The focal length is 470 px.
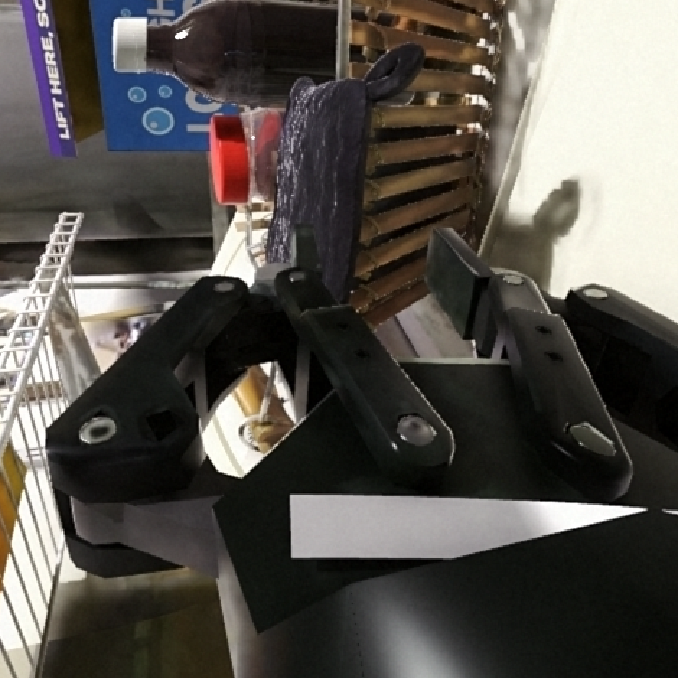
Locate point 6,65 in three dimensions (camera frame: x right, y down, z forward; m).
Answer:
(-0.557, -0.460, 0.634)

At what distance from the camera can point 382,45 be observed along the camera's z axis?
17.5cm

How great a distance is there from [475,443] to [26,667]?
631mm

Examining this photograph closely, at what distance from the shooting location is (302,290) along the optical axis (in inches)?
4.47

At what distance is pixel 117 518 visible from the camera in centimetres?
7.9

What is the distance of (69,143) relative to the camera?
443mm

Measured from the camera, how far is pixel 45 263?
0.47 metres

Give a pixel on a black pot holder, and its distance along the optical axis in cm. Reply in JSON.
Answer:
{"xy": [341, 142], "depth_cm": 16.1}

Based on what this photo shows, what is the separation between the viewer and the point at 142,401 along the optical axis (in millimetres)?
80

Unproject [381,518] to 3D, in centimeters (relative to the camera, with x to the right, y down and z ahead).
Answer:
(0.4, 2.0, 7.0)

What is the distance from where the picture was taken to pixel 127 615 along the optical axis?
0.58 m

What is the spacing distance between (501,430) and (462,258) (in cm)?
6.9

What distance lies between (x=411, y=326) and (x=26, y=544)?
0.41 metres

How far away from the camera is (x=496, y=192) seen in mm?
241
